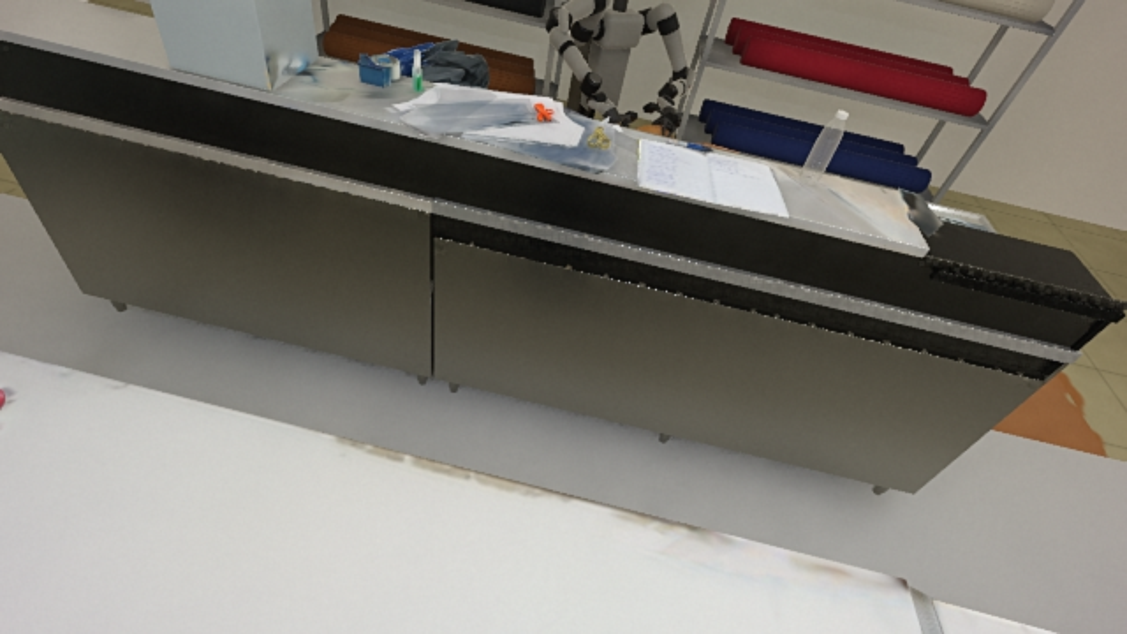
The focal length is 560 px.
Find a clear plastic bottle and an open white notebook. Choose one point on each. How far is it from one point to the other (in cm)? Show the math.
Clear plastic bottle: at (823, 141), depth: about 160.3 cm
Open white notebook: at (668, 164), depth: about 162.6 cm
Offset across the image: about 44.3 cm
Depth offset = 162.6 - 160.3 = 2.3 cm
Distance = sqrt(offset across the image^2 + depth offset^2) = sqrt(44.3^2 + 2.3^2) = 44.4 cm
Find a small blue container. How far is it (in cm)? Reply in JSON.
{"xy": [375, 66], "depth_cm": 168.0}
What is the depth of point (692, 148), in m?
1.734
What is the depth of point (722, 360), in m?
1.946
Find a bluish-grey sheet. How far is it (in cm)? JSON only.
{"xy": [559, 155], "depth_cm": 157.1}
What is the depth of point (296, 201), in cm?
180.1
